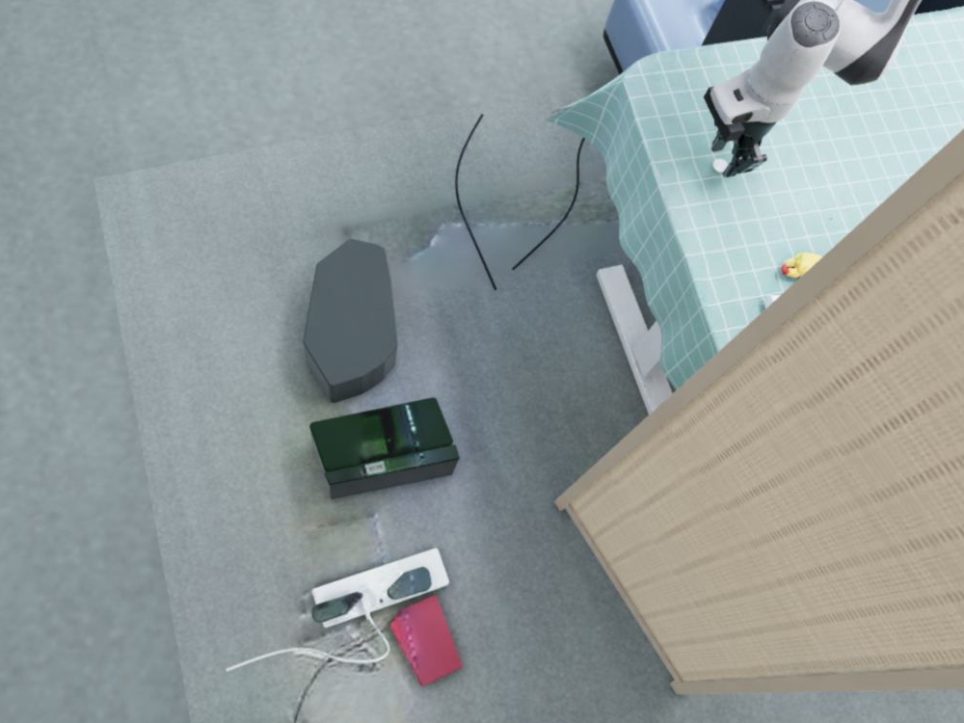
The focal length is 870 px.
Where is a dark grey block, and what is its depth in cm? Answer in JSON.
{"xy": [345, 307], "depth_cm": 210.4}
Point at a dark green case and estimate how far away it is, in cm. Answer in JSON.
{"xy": [377, 438], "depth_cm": 197.7}
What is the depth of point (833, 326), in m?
0.962
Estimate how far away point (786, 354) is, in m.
1.059
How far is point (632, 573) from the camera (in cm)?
188.0
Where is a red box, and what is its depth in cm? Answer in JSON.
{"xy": [432, 649], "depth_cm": 194.9}
